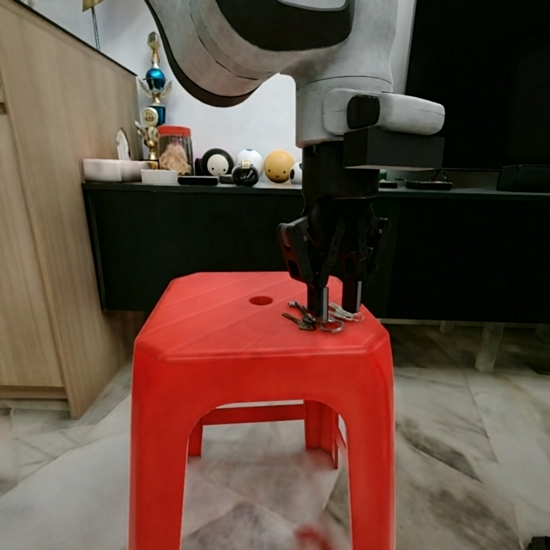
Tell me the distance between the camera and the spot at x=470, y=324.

About 1.405 meters from the camera.

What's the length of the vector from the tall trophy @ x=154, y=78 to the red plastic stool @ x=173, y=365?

1.113 meters or so.

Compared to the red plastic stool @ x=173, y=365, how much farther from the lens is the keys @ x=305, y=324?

I'd say 0.067 meters.

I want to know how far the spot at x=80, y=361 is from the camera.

I'd say 0.835 meters.

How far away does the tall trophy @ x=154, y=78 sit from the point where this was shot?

Approximately 1.087 meters.

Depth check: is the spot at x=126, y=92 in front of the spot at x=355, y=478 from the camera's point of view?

no

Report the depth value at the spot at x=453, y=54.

It's roughly 0.965 meters from the lens.

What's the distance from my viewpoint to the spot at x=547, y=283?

Approximately 0.877 meters.

